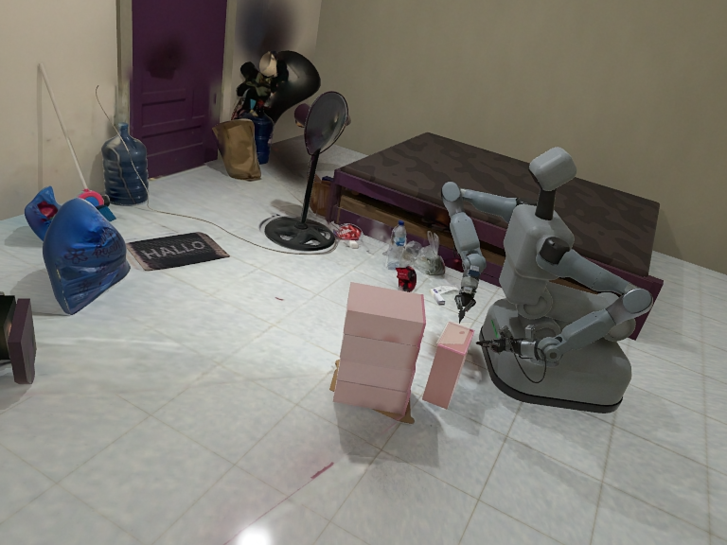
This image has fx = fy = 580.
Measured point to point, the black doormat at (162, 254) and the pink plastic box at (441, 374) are 1.7 m apart.
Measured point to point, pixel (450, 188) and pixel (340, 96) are 1.1 m apart.
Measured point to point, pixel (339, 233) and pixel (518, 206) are 1.5 m apart.
